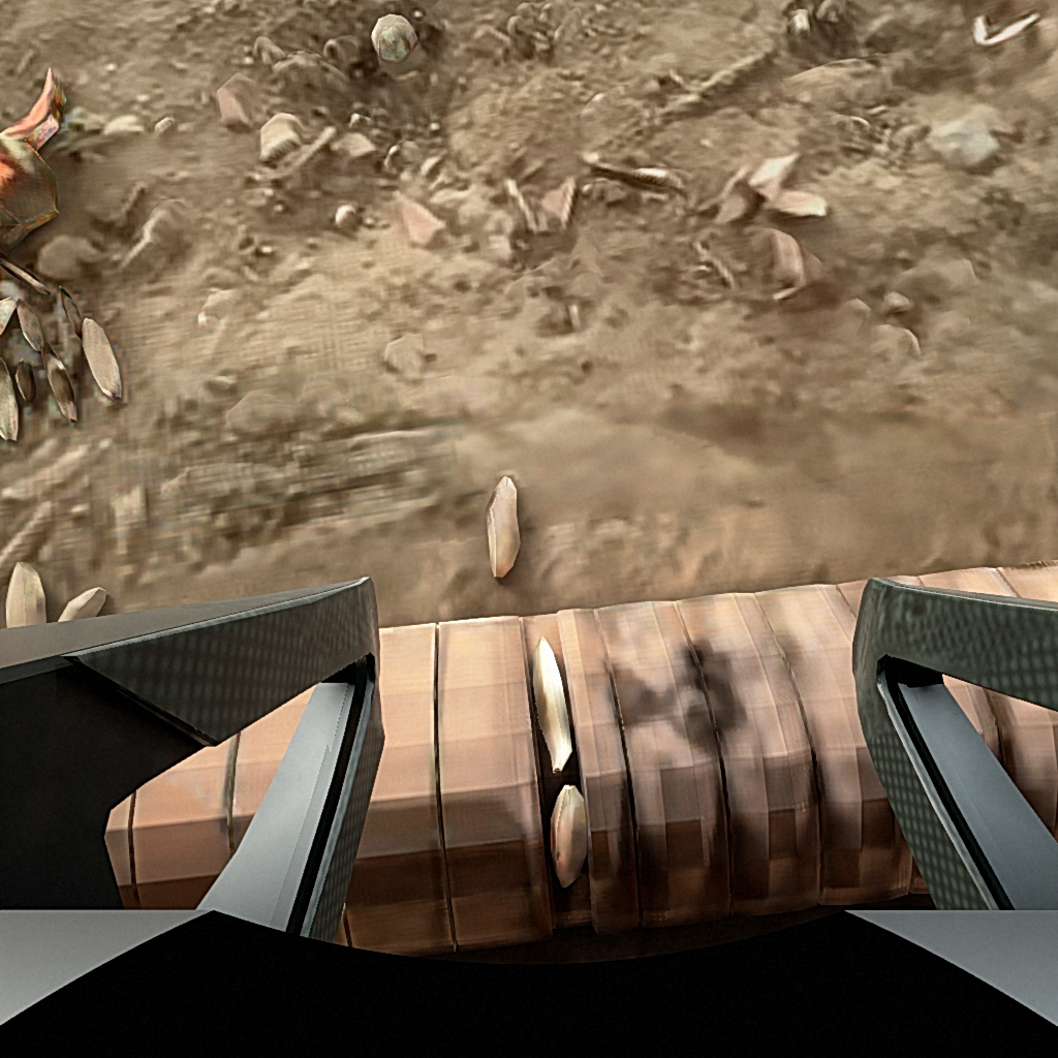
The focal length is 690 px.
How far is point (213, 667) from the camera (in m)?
0.049
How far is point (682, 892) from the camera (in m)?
0.147
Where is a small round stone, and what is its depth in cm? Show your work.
Position in the image: (399, 40)
Endpoints: (375, 49), (412, 27)
Apparent span = sqrt((412 - 375)^2 + (49 - 27)^2) = 43 px
Actual span ≈ 1.3 cm
Distance from the camera = focal length * actual span / apparent span = 690 * 1.3 / 43 = 20.9 cm
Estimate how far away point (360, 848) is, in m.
0.141
